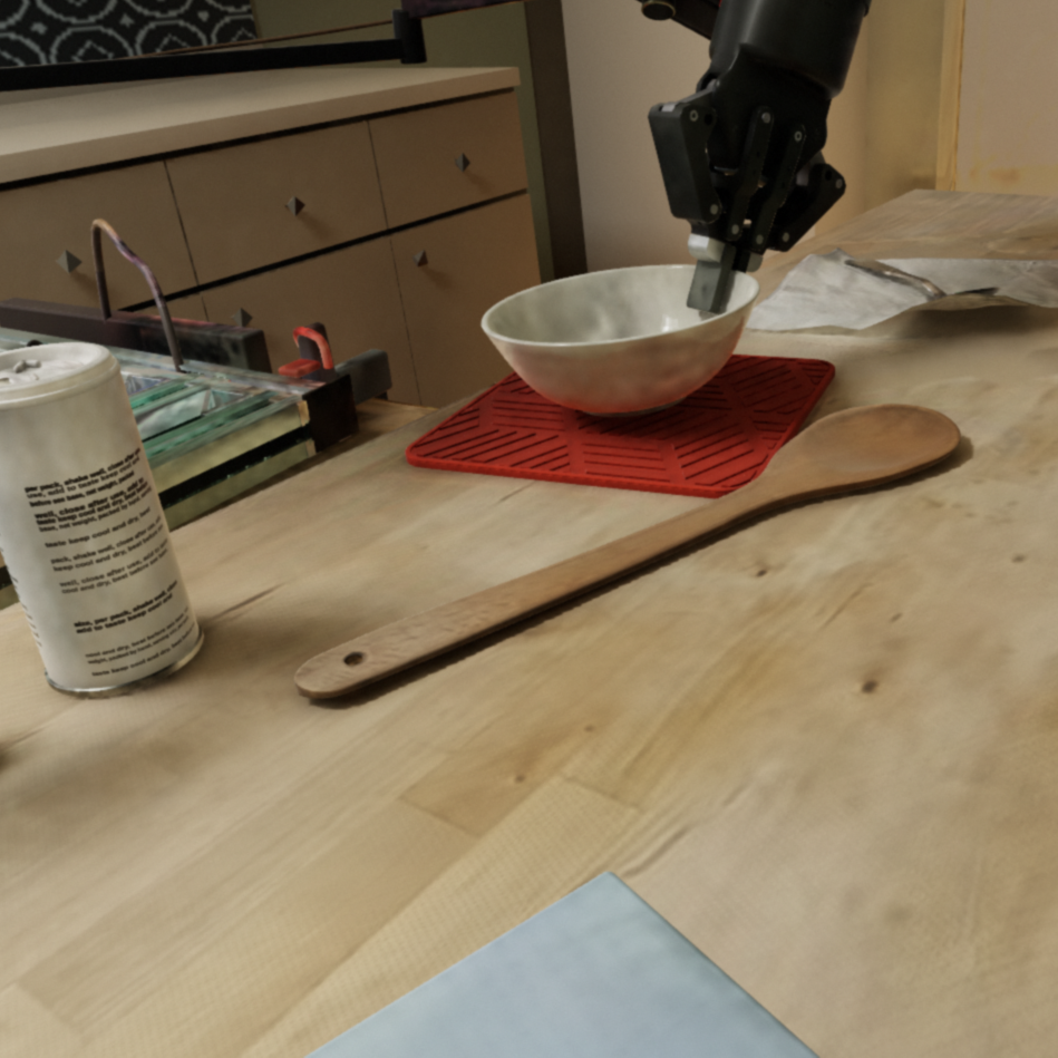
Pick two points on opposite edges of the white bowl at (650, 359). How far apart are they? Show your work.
Physical span ~ 11.9 cm
Opposite edges: (503, 357), (745, 327)
Apparent span = sqrt((745 - 503)**2 + (357 - 327)**2) = 244 px
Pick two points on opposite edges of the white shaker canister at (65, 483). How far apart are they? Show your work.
Physical span ~ 12.1 cm
Opposite edges: (23, 347), (130, 689)
Apparent span = sqrt((130 - 23)**2 + (689 - 347)**2) = 358 px
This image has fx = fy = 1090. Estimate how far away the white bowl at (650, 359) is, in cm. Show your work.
Depth = focal length * physical span / apparent span = 1090 * 11.9 / 244 = 53.2 cm
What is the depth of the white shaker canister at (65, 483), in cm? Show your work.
Depth = focal length * physical span / apparent span = 1090 * 12.1 / 358 = 36.8 cm
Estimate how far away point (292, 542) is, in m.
0.48
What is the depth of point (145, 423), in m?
0.68
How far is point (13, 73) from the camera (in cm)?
100.5
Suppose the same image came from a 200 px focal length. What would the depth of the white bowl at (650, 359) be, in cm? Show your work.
Depth = focal length * physical span / apparent span = 200 * 11.9 / 244 = 9.8 cm
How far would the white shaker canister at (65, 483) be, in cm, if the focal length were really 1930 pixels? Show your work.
Depth = focal length * physical span / apparent span = 1930 * 12.1 / 358 = 65.2 cm
